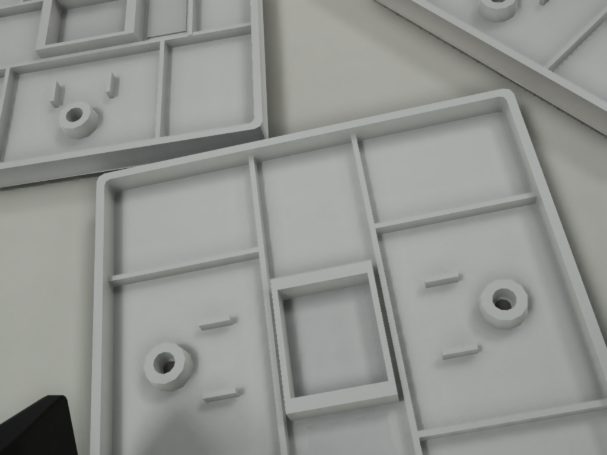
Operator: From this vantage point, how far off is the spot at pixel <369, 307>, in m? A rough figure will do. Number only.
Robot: 0.13
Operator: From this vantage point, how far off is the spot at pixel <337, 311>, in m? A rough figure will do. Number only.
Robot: 0.13
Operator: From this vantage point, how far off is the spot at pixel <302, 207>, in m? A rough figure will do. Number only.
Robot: 0.14
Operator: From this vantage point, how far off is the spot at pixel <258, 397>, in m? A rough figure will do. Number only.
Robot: 0.13
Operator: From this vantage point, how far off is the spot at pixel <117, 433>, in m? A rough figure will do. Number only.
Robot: 0.13
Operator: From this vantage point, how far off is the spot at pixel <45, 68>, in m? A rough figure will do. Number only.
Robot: 0.18
